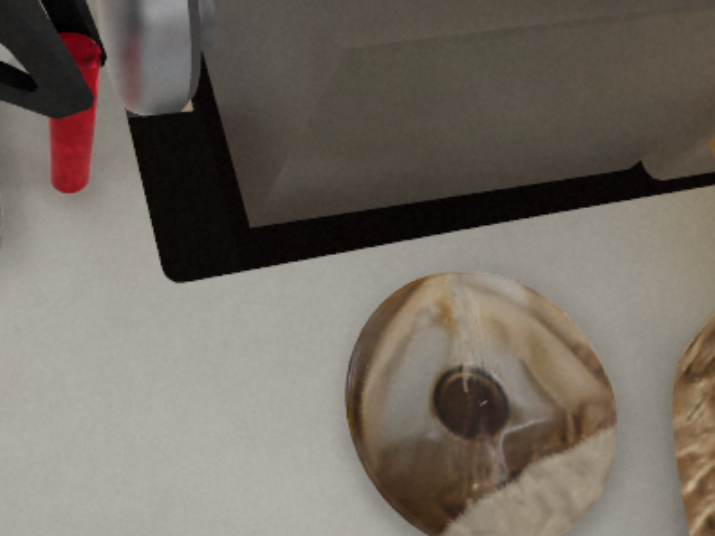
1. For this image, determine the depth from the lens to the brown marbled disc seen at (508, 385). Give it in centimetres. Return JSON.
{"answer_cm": 30.3}
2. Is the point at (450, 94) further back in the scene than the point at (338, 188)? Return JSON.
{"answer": false}
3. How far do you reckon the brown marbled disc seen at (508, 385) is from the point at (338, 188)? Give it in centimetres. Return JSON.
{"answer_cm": 8.7}
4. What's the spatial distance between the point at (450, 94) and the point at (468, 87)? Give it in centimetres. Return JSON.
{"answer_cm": 0.5}
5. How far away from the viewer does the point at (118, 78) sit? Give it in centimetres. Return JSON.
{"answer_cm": 25.6}
